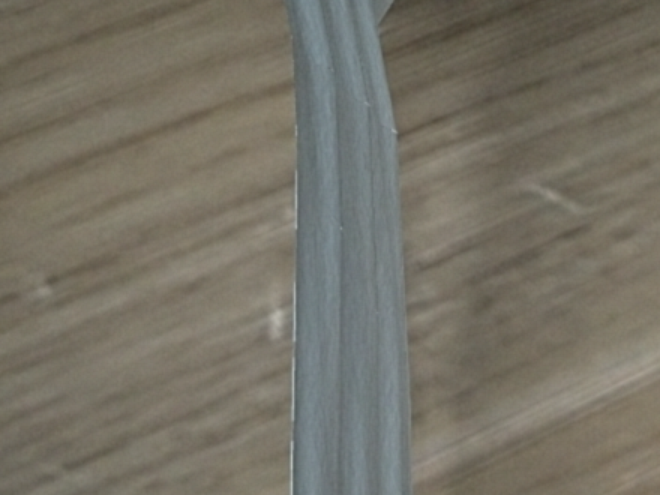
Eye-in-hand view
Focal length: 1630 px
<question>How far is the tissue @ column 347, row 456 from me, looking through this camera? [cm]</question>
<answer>14.5</answer>
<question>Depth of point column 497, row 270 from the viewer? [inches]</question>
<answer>8.2</answer>
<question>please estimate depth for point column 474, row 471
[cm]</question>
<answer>19.2</answer>
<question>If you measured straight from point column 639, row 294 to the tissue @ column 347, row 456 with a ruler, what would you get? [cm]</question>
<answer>7.2</answer>
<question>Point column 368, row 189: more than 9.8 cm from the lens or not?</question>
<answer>yep</answer>
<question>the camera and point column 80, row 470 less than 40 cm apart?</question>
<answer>yep</answer>
